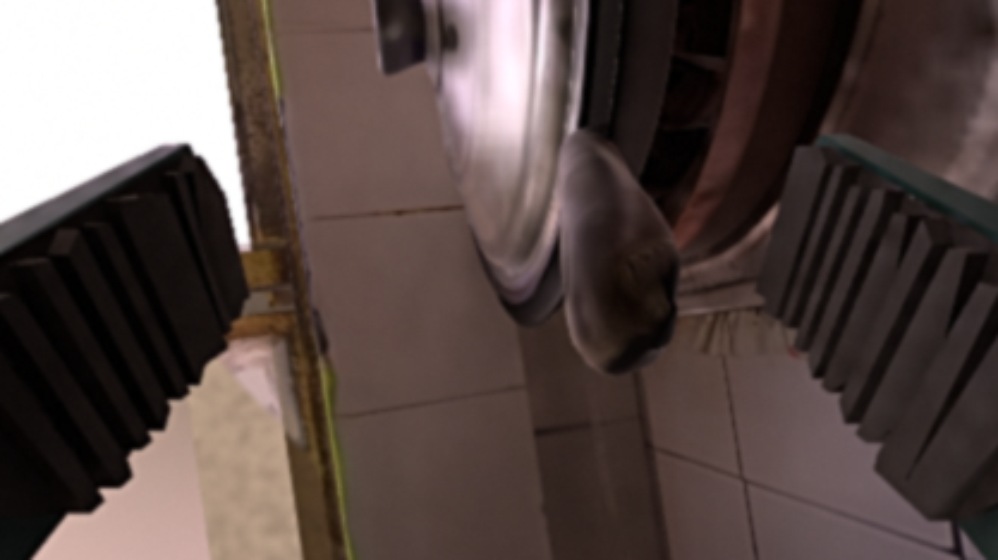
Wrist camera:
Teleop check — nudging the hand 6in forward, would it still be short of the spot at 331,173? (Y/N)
Y

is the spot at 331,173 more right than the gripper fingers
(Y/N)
N

